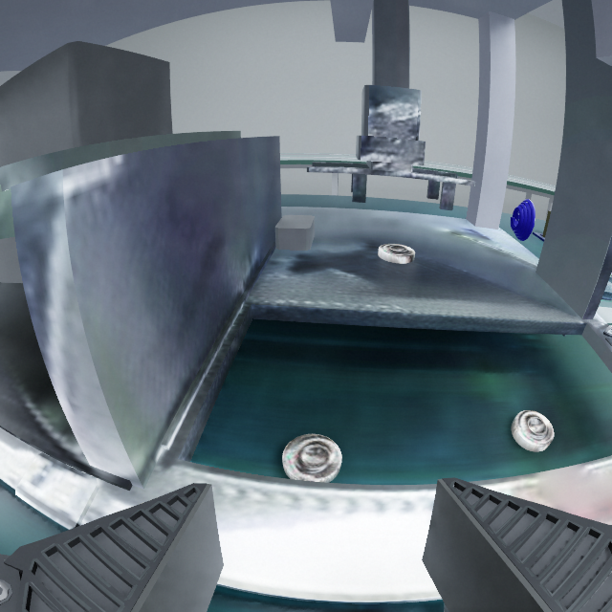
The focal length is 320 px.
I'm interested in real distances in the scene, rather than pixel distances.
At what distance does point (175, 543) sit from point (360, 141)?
37.1 cm

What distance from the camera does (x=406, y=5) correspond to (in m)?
0.235

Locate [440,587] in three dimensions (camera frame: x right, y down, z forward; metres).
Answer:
(0.031, 0.064, 0.047)

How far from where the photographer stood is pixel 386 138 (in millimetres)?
314

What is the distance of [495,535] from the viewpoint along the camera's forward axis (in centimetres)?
3.7

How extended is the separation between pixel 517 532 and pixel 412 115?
377mm

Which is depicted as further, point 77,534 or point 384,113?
point 384,113

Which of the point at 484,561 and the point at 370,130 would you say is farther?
the point at 370,130

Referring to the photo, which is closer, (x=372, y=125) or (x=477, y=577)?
(x=477, y=577)

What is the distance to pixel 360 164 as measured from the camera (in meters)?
0.388

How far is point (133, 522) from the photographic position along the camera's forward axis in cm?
4.2

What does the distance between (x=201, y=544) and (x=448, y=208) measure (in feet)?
1.277

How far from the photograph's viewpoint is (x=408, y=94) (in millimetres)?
287

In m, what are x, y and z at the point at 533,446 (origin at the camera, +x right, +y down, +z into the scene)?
(0.154, 0.095, 0.161)

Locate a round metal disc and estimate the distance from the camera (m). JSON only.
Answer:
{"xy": [404, 256], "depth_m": 0.271}

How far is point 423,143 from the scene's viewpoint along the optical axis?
0.310 meters

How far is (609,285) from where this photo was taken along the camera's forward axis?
0.321m

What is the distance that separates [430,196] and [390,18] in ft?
0.810
